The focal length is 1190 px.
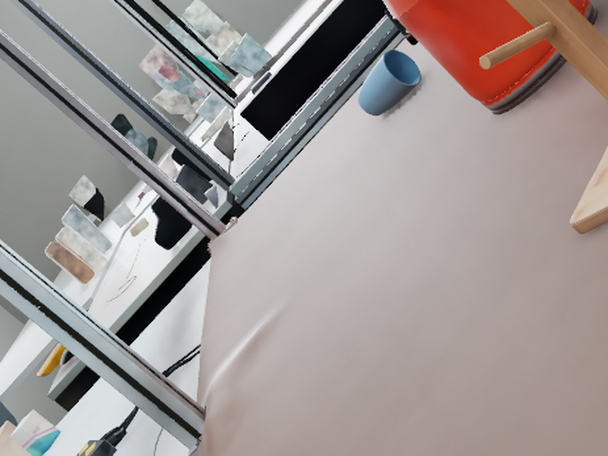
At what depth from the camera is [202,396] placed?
164.8cm

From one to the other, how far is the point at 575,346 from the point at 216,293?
1411mm

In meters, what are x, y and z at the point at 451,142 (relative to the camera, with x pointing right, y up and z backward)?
(0.192, 0.111, -1.541)

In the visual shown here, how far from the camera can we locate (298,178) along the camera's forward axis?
2391mm

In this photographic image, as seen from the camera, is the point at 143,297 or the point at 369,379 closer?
the point at 369,379

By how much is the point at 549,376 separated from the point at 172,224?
2.579m

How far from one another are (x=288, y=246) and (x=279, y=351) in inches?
18.90

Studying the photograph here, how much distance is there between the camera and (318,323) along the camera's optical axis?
56.01 inches

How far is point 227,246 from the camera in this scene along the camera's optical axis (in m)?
2.482

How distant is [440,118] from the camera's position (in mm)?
1699

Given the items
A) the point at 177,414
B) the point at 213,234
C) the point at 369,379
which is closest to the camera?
the point at 369,379

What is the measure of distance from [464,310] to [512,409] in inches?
9.04

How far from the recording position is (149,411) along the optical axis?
1.441m

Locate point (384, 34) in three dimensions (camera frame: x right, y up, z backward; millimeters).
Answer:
(218, 526, -3226)

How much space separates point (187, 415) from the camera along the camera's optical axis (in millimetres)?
1445

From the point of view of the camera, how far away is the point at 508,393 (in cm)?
84.1

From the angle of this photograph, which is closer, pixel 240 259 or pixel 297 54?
pixel 240 259
